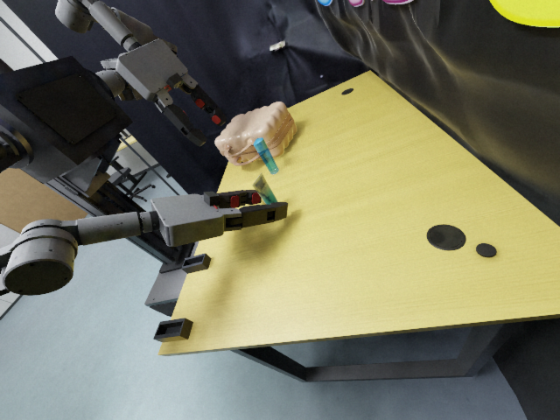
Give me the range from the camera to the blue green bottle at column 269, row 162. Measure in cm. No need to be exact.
76
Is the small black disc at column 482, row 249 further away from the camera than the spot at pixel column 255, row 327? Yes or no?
No
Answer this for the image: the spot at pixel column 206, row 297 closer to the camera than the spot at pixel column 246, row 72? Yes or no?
Yes
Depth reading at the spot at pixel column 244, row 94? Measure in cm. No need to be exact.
146
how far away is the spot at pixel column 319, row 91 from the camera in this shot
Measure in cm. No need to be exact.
139
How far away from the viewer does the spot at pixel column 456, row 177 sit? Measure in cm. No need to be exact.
47
